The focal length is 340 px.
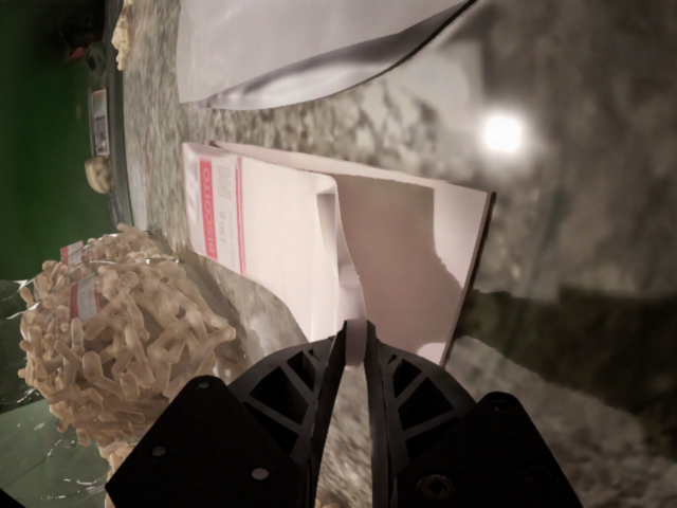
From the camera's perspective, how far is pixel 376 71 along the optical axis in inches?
5.16

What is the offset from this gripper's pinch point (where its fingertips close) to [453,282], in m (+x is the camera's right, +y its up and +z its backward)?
(0.041, 0.017, -0.007)

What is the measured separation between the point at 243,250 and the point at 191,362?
129 mm

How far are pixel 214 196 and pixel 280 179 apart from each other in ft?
0.30

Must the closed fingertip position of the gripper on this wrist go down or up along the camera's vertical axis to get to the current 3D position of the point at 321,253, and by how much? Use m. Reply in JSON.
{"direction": "up", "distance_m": 0.028}

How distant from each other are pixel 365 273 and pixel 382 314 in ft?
0.07

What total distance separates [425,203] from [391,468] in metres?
0.10

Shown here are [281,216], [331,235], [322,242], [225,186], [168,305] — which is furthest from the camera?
[168,305]

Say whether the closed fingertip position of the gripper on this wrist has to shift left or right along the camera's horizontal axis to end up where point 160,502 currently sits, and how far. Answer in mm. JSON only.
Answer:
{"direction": "left", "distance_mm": 26}

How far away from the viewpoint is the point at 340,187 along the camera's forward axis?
0.537 ft

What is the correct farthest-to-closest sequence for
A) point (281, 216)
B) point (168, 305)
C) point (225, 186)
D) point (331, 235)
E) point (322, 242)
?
point (168, 305) > point (225, 186) > point (281, 216) > point (322, 242) > point (331, 235)

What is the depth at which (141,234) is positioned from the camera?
0.46 metres

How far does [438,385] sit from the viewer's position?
7.2 centimetres

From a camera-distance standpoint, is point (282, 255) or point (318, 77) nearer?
point (318, 77)

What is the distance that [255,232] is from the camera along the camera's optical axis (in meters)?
0.23

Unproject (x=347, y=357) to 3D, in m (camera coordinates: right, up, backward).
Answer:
(0.003, -0.034, -0.111)

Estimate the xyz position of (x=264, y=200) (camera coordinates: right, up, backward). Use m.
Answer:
(-0.045, 0.033, -0.207)

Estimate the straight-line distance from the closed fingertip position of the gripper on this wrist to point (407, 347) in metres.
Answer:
0.05

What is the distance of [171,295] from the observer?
1.005ft

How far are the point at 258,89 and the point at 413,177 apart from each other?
0.412 feet

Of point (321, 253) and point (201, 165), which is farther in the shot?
point (201, 165)

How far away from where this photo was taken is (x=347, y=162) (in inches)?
6.19

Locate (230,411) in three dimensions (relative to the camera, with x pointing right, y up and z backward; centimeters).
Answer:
(-1.8, -2.6, -5.0)

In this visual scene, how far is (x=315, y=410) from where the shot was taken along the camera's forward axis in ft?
0.21

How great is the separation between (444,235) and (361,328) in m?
0.05

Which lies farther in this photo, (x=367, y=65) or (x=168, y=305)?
(x=168, y=305)

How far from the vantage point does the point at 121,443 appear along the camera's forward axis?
0.26 meters
